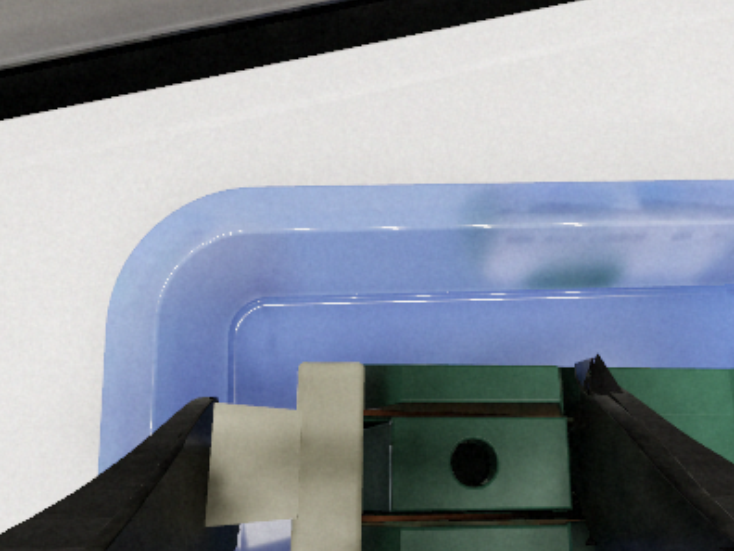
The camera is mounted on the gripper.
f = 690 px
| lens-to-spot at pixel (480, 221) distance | 17.4 cm |
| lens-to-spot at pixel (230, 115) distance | 22.0 cm |
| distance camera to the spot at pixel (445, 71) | 22.1 cm |
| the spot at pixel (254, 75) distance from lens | 22.2 cm |
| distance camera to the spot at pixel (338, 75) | 22.1 cm |
